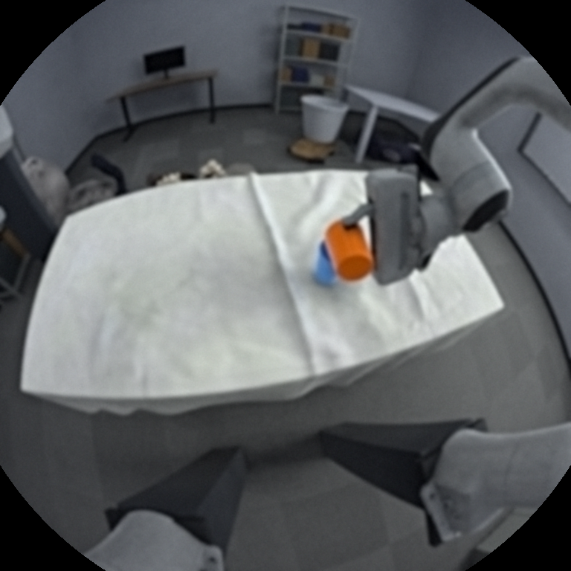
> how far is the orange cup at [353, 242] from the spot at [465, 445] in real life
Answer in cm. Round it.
Roughly 37 centimetres
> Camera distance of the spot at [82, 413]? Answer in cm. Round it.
Roughly 78 centimetres
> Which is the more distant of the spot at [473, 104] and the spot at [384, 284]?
The spot at [384, 284]
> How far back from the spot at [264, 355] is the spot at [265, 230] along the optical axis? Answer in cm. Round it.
Roughly 15 centimetres
